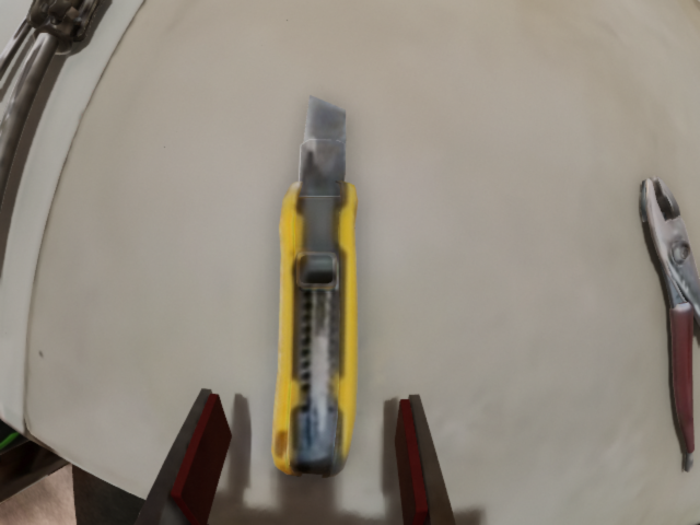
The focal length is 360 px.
Give me the fingertip distance to the surface at (325, 440). Give it in metres. Leave out the unit.
0.036
Left or right: which way must the jaws travel to line up with the red handled pliers seen at (683, 304)?
right
So is the yellow utility knife seen at (306, 357) closer to the fingertips, or the surface at (10, 125)?
yellow utility knife seen at (306, 357)
How far to the left or right of where the gripper is pointing is the surface at (335, 265)? Give it in metres.
right: 0.008
Tool tip moves 0.08 m along its heading. Still short of the red handled pliers seen at (683, 304) afterwards? Answer yes or no.
no
